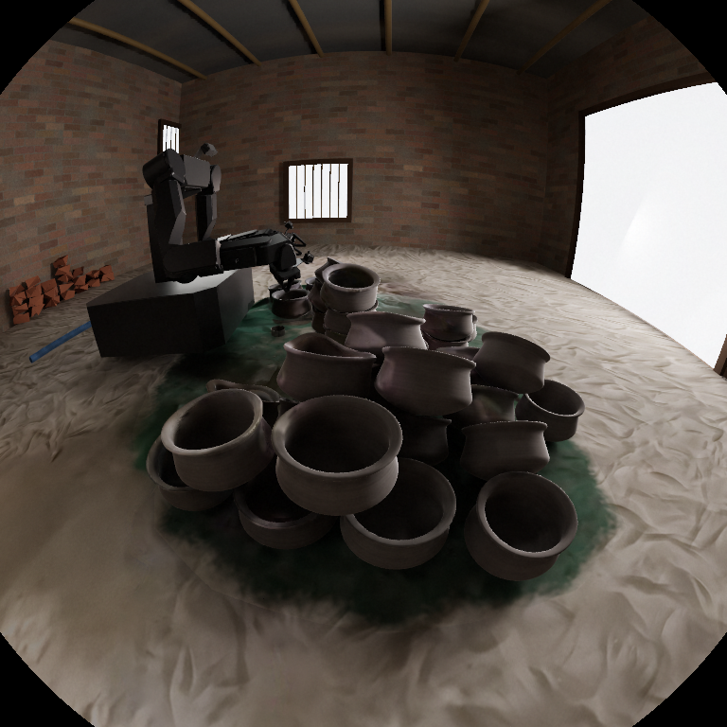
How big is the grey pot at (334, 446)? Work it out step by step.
Actual size ≈ 14.9 cm
Opposite edges: (276, 455), (396, 455)
Size in the image = 396 - 276 = 120 px
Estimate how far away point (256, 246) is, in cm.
80.0
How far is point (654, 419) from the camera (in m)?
0.72
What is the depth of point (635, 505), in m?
0.46
